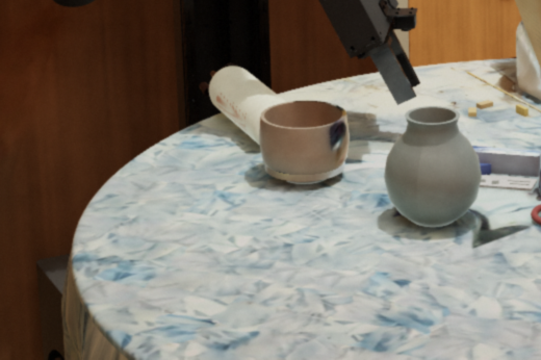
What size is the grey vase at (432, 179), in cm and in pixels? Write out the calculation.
Real span: about 13.1 cm
Opposite edges: (432, 106), (432, 226)
Span in the image = 226 - 106 = 120 px
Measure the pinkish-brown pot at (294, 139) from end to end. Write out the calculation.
Real span: about 10.3 cm
Opposite edges: (259, 142), (349, 142)
Span in the image = 349 - 259 = 90 px
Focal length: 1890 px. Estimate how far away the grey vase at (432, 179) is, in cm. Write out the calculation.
Depth = focal length * real span / span in the image = 1890 * 13.1 / 120 = 206.3 cm
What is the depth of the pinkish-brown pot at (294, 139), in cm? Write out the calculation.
Depth = focal length * real span / span in the image = 1890 * 10.3 / 90 = 216.3 cm
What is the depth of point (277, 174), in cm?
216.6
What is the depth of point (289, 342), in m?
1.790
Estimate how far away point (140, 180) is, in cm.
220.0
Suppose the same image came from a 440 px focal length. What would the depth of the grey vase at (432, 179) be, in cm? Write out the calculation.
Depth = focal length * real span / span in the image = 440 * 13.1 / 120 = 48.0 cm
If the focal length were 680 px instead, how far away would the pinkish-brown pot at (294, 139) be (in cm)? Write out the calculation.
Depth = focal length * real span / span in the image = 680 * 10.3 / 90 = 77.8 cm
